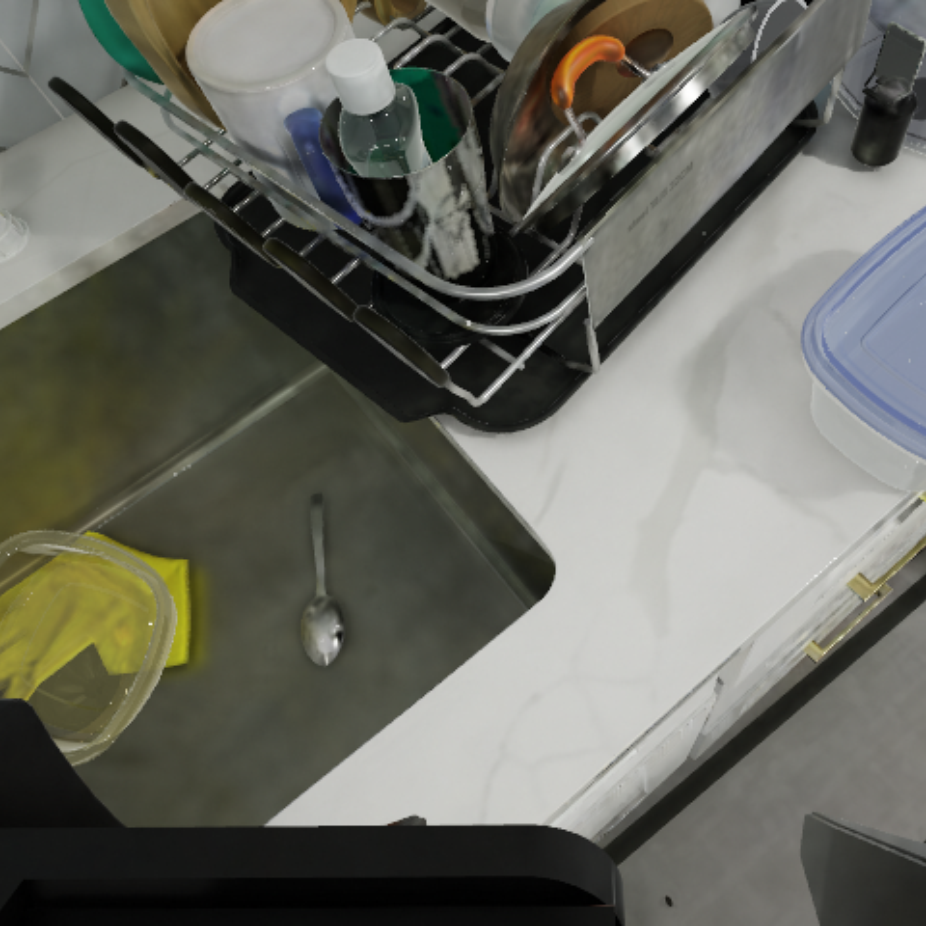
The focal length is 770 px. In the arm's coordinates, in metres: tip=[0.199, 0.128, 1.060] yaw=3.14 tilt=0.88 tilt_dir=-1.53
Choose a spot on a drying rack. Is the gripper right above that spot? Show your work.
Drying rack: pixel (649, 230)
Going straight down, the gripper lands at: (642, 839)
Offset right in the image ~ 0.021 m
Offset up in the image ~ 0.270 m
Image right, in the arm's axes = (cos(yaw), sin(yaw)) = (cos(3.14), sin(3.14)) = (-1.000, 0.002)
Image up, in the arm's axes = (-sin(yaw), cos(yaw)) = (-0.002, -1.000)
Move = offset right * image right + offset up * image up = 0.021 * (-1.000, 0.002) + 0.270 * (-0.002, -1.000) = (-0.022, -0.270) m
New position = tip + move = (0.199, 0.128) + (-0.022, -0.270) = (0.177, -0.142) m
Distance to move = sqrt((-0.022)**2 + (-0.270)**2) = 0.271 m
Lined up (within 0.02 m)? 0.271 >= 0.02, so no
